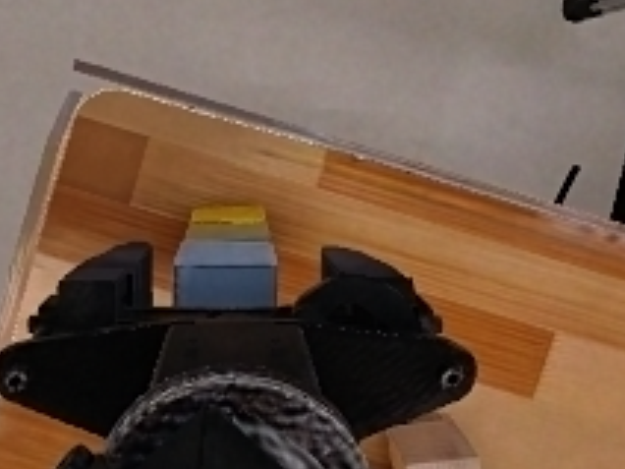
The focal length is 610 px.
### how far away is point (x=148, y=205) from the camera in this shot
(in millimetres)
Close to 253 mm.

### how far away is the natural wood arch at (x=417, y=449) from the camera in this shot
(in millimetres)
Close to 267 mm.

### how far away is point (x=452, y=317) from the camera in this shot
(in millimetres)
Close to 280 mm.

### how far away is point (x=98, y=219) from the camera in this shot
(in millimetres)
Close to 252 mm.

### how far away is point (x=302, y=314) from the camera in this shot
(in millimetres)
Close to 139 mm.

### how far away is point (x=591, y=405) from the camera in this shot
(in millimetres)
Close to 296 mm.

